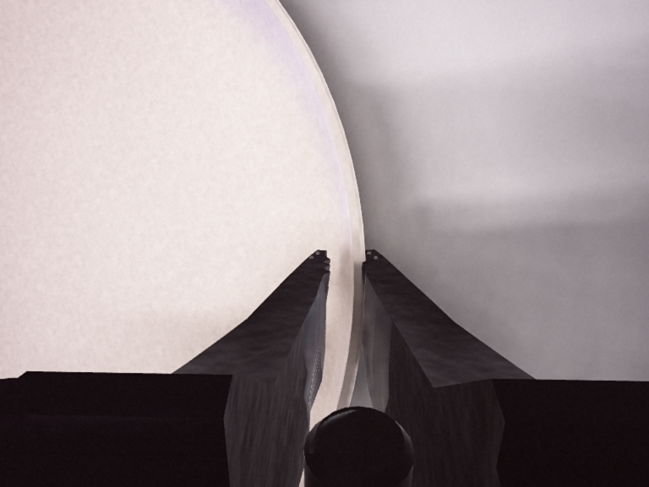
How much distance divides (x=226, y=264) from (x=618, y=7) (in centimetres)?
11.1

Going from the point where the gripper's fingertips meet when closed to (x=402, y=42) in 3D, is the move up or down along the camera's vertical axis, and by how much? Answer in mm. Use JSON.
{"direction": "up", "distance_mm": 57}

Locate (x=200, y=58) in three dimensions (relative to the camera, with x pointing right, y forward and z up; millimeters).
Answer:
(-33, 166, 48)

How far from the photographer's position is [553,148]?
146 mm

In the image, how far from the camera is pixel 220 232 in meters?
0.17

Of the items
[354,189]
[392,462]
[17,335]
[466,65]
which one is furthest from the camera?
[17,335]

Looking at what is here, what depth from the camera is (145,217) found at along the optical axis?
17.2 cm

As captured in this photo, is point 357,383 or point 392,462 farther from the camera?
point 357,383

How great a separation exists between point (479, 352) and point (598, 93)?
0.08 m

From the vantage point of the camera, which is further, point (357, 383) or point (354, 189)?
point (357, 383)

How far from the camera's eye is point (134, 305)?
172 mm

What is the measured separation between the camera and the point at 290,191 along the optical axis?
6.15 inches

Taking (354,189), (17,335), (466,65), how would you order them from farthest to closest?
1. (17,335)
2. (466,65)
3. (354,189)

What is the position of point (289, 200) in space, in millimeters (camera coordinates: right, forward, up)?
(-9, 156, 11)

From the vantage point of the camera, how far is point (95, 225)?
177mm

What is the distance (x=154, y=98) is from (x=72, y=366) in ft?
0.26

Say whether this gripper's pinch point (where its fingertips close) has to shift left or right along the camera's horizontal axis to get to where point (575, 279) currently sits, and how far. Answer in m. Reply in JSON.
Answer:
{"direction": "right", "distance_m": 0.052}

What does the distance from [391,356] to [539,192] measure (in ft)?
0.21

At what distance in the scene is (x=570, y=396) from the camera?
0.06 meters

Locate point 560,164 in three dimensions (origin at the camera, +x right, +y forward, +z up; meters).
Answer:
(0.054, 0.145, 0.018)

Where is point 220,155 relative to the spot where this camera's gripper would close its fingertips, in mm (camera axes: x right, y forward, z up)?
(-32, 24, 30)

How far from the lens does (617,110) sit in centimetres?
14.2

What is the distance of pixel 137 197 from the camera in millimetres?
173

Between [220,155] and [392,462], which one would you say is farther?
[220,155]

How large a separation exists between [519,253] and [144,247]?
9.7cm

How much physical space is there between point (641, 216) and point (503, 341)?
41 mm

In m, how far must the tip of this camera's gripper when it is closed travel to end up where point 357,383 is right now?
0.03
